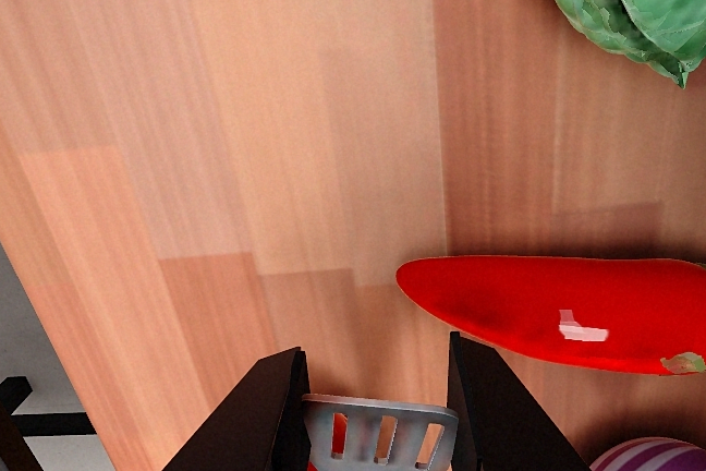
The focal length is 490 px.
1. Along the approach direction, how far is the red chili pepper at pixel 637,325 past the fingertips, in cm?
1.7 cm
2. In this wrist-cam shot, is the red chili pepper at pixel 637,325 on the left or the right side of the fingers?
right
